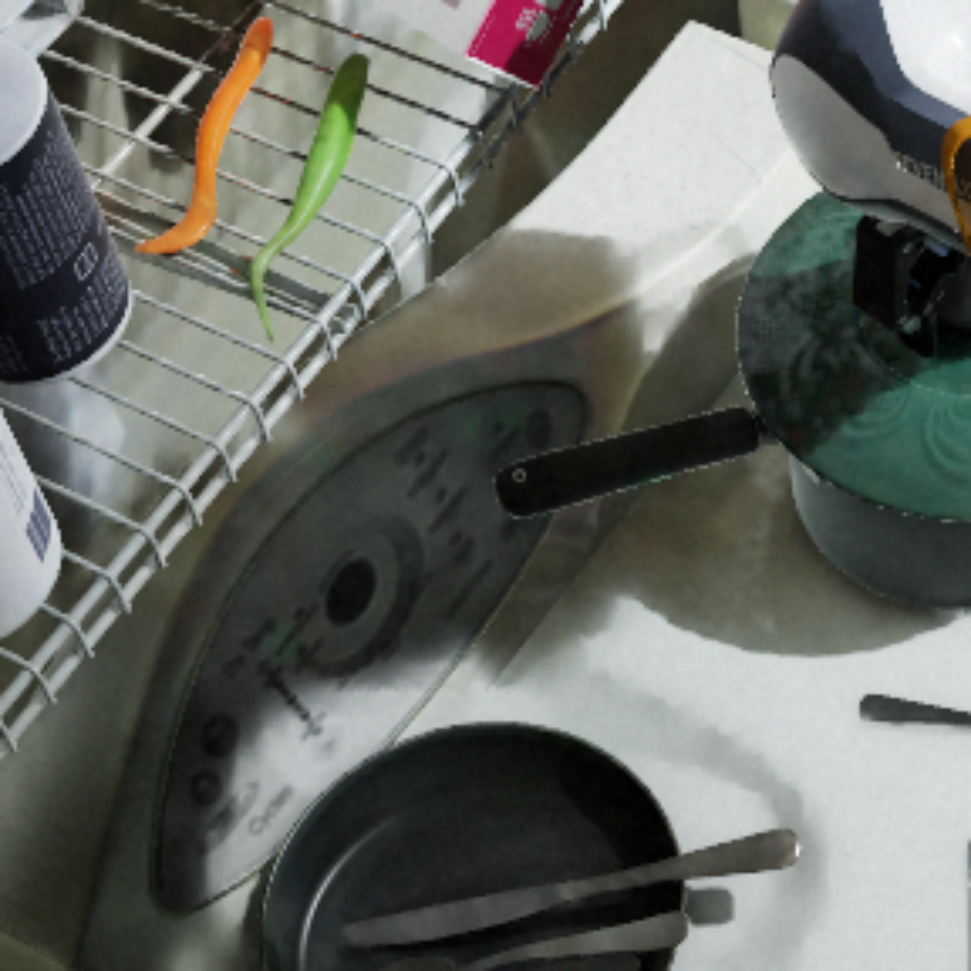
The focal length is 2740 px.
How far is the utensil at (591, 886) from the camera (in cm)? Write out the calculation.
Real size ≈ 23.3 cm
Edge pixels: (337, 937), (798, 845)
Size in the image = √((798 - 337)² + (937 - 845)²) = 470 px
Depth = focal length · real size / size in the image = 2740 · 23.3 / 470 = 135.8 cm
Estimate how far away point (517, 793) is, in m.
1.40
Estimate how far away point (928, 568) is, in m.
1.41
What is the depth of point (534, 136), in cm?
200.3
